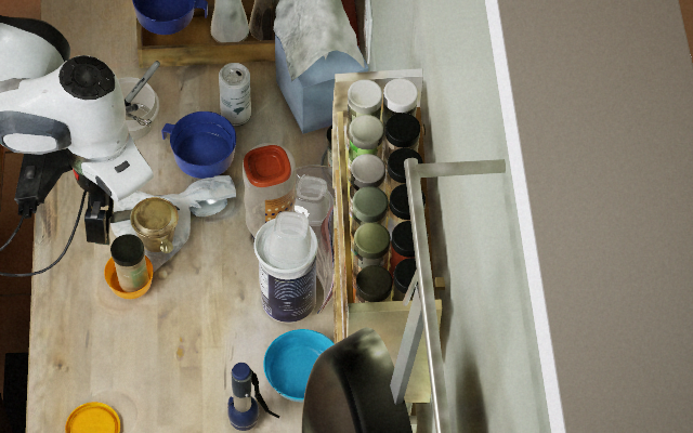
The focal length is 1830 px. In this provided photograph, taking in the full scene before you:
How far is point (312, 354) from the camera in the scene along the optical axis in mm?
2770

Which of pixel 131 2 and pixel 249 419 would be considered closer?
pixel 249 419

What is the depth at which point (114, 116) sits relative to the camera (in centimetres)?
236.6

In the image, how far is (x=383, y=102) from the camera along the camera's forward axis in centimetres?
214.8

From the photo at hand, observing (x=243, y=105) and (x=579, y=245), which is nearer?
(x=579, y=245)

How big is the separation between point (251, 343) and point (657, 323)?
4.860 ft

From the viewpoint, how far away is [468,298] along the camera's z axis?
1881mm

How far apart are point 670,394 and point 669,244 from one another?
0.125 meters

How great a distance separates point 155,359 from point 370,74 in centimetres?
78.0

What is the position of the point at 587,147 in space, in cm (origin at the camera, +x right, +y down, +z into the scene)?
(18.8, -5.4, 143.0)

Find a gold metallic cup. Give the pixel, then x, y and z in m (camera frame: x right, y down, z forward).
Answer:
[160,214], at (-0.285, -0.002, 2.812)

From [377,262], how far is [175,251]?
86.2 cm

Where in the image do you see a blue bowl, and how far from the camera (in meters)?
(199, 152), 2.953 meters

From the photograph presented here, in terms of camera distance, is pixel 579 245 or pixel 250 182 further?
pixel 250 182

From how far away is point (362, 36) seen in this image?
300.9 centimetres

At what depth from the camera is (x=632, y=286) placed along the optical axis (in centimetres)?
136.9

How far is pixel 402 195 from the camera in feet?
6.764

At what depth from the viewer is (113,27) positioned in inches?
121.36

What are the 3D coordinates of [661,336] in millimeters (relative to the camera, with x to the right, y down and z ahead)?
(231, 88, 1348)
